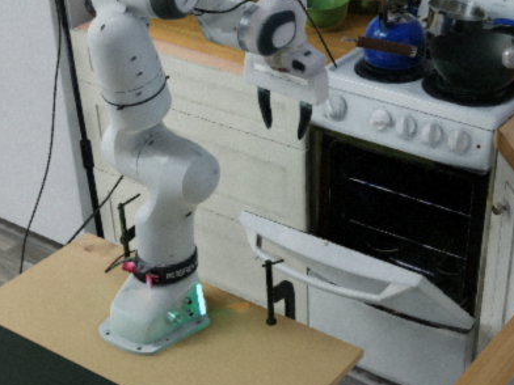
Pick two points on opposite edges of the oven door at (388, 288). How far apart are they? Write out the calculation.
Real span ≈ 61.4 cm
Opposite edges: (247, 237), (474, 319)
Span in pixels = √((474 - 247)² + (319 - 237)²) = 241 px
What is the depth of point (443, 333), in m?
2.65
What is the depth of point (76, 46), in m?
3.02
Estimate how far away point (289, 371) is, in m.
1.86
